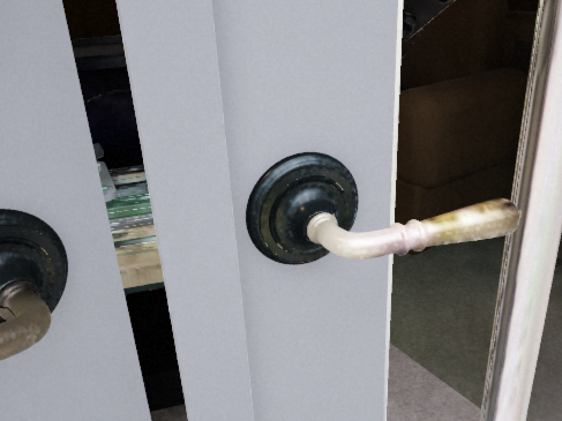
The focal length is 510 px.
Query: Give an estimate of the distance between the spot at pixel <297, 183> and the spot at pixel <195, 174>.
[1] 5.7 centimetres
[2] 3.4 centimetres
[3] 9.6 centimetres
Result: [1]
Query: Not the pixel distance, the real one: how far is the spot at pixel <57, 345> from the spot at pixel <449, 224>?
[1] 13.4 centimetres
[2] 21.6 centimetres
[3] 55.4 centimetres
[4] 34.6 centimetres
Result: [2]
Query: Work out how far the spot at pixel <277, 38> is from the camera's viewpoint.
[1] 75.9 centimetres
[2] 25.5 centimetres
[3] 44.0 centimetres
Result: [2]
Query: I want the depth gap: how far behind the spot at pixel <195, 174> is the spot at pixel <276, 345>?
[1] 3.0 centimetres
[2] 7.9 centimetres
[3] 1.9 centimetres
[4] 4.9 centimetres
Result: [2]
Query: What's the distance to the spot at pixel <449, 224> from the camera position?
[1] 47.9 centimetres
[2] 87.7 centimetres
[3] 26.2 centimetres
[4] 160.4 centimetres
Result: [3]
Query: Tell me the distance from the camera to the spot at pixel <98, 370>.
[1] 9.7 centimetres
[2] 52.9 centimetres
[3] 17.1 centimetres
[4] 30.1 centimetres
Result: [4]
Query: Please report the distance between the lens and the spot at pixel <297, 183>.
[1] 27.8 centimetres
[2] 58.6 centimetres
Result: [1]
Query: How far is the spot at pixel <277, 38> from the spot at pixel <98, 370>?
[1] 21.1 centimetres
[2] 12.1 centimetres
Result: [1]
